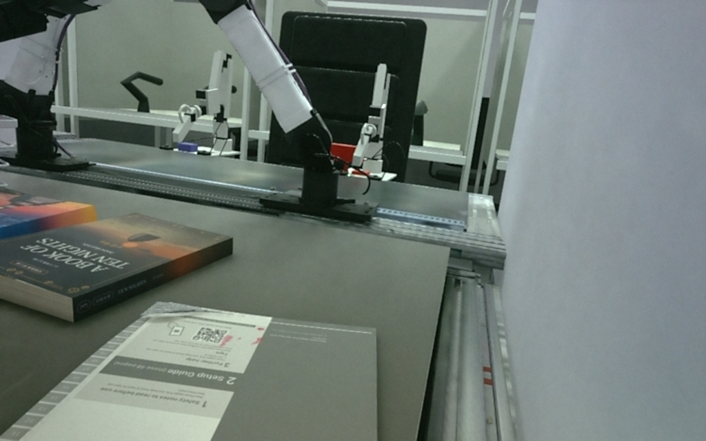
1. Is it point <75, 374> or point <185, 173> that's closer to the camera?
Looks like point <75, 374>.
2. I need to know if point <119, 242> is closer than 60 centimetres to the camera.
Yes
3. Can you estimate how far point <290, 58> is from point <119, 242>? Round it.
Around 138 centimetres, point to point.
4. Point <87, 363> and point <260, 40>: which one is nearer to the camera?
The closer one is point <87, 363>.
5. I need to know: is point <290, 58> over 83 centimetres from the camera?
Yes
